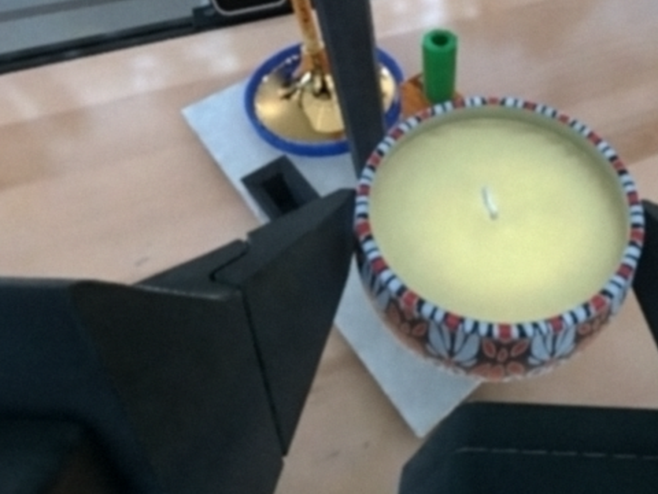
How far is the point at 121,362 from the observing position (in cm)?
4.8

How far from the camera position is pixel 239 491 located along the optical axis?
0.234 ft

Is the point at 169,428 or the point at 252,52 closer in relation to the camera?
the point at 169,428

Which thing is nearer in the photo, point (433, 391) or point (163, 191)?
point (433, 391)

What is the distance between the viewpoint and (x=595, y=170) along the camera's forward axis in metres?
0.09

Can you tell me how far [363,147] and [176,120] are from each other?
0.13 m

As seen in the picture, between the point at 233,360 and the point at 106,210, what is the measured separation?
0.635 feet

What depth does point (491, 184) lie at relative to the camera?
0.309ft

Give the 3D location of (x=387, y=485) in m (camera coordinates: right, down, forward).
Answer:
(0.022, 0.076, 0.155)

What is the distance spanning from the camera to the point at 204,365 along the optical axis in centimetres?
6.0

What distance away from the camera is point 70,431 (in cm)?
5.0

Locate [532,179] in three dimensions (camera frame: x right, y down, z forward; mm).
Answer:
(47, -16, 92)

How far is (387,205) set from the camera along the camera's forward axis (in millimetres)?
97

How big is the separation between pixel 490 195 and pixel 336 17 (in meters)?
0.07

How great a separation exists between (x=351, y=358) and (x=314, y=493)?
0.141 ft

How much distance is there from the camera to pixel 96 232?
231mm

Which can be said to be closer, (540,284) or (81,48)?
(540,284)
